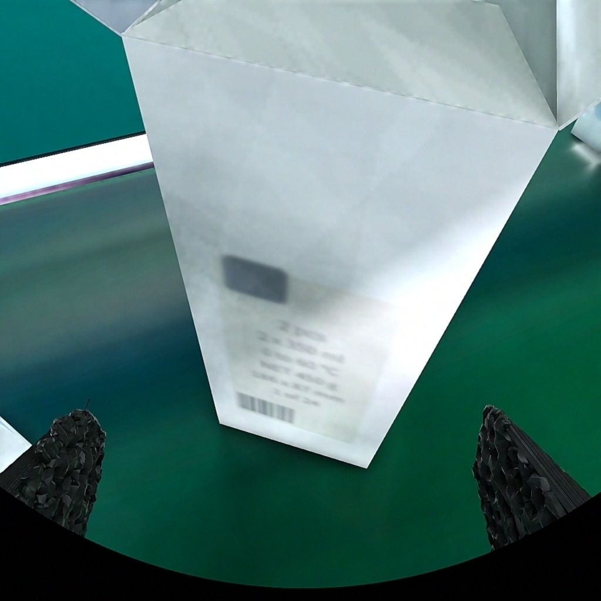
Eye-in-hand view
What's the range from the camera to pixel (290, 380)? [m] 0.203 m
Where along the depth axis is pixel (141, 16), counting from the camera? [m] 0.102 m
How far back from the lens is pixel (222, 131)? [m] 0.110 m
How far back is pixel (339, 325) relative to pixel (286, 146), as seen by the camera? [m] 0.051 m
